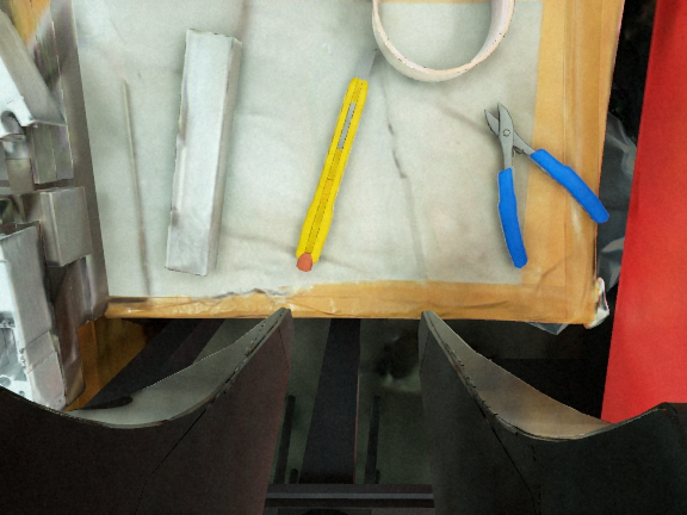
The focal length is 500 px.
[request] Distance of the light grey block located at (x=211, y=81) relative to the yellow utility knife located at (x=311, y=244)?
[reply] 5.3in
[request] Need to know the nearer one: the surface at (x=2, y=293) or the blue handled pliers located at (x=511, y=210).
[reply] the surface at (x=2, y=293)
[request] Report the depth value at the light grey block located at (x=211, y=81).
[reply] 13.7in
[request] How much further from the lens than the surface at (x=452, y=385) is the tape roll located at (x=497, y=31)?
[reply] 8.6in
[request] Could you tell me how far apart the tape roll located at (x=497, y=31) and the blue handled pliers located at (x=511, y=210) really are?
[reply] 4.9in
[request] closest to cam between the surface at (x=616, y=186) and the surface at (x=65, y=154)?
[reply] the surface at (x=65, y=154)
[request] Which one's nearer, the yellow utility knife located at (x=311, y=244) or the surface at (x=260, y=335)?
[reply] the surface at (x=260, y=335)
[request] Tell me the distance between the camera and the surface at (x=131, y=409).
[reply] 2.9in
